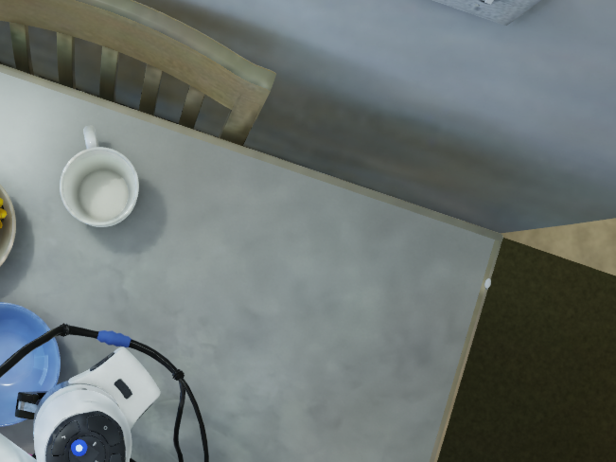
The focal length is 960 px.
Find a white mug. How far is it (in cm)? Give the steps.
Location: (95, 188)
Opposite edges: (67, 163), (137, 198)
Span in the image = √((137 - 67)² + (198 - 163)²) = 78 px
True span ≈ 9.4 cm
Depth = focal length · true span / span in the image = 960 · 9.4 / 78 = 115.7 cm
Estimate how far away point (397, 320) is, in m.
1.27
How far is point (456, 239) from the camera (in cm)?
128.8
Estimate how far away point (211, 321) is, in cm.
126.5
